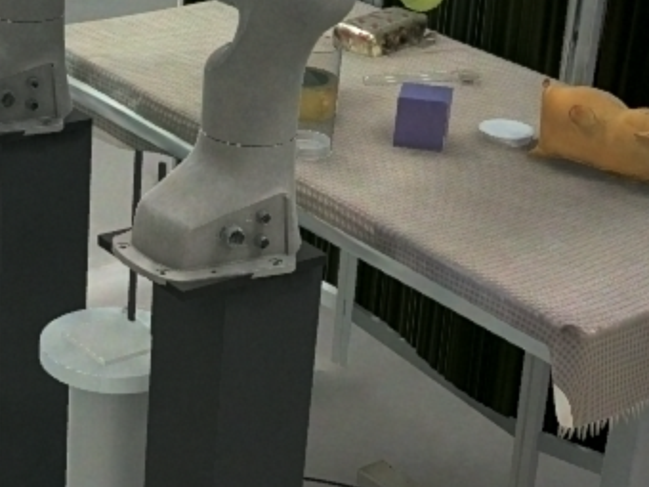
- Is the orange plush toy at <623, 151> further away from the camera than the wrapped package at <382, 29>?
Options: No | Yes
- No
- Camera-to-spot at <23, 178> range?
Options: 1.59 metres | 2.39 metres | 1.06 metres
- 2.39 metres
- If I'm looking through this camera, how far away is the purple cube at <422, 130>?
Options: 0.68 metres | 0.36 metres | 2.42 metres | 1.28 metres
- 2.42 metres
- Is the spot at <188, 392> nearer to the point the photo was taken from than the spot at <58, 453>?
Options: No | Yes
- Yes
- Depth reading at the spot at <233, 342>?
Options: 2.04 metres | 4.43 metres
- 2.04 metres
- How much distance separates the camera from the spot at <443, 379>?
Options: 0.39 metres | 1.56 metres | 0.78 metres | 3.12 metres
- 3.12 metres
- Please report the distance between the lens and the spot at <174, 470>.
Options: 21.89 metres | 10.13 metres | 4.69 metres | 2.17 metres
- 2.17 metres
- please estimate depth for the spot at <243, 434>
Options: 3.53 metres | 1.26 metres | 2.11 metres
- 2.11 metres
